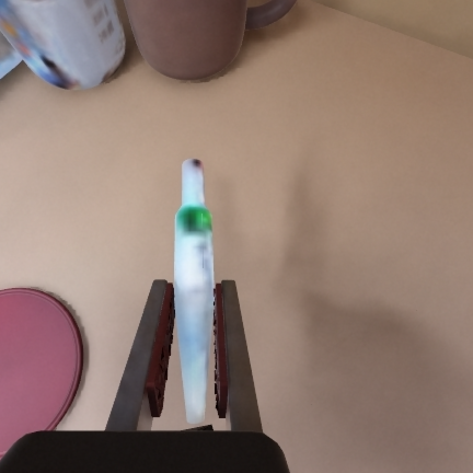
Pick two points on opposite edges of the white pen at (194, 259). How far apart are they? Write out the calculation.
Physical span ≈ 10.1 cm
Edge pixels: (194, 159), (194, 423)
Span in the image = 423 - 159 = 264 px
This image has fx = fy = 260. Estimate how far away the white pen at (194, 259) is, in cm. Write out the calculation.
Depth = focal length × physical span / span in the image = 260 × 10.1 / 264 = 9.9 cm
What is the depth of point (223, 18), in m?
0.169
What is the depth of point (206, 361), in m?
0.093
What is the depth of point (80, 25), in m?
0.169
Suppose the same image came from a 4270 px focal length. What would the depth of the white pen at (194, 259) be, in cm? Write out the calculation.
Depth = focal length × physical span / span in the image = 4270 × 10.1 / 264 = 163.4 cm
